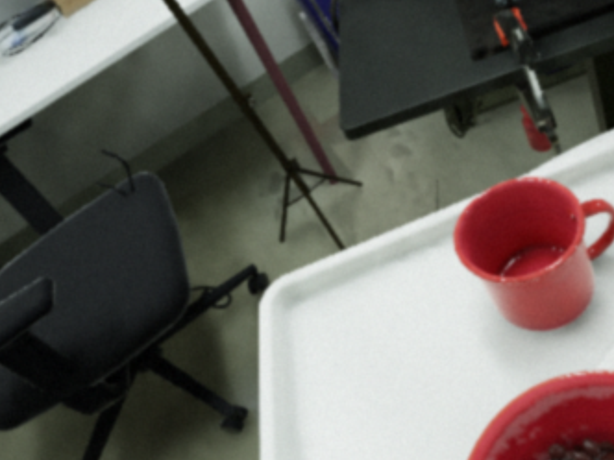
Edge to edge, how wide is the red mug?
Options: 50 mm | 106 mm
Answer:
106 mm
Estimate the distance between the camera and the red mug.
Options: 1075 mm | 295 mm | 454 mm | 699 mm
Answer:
454 mm
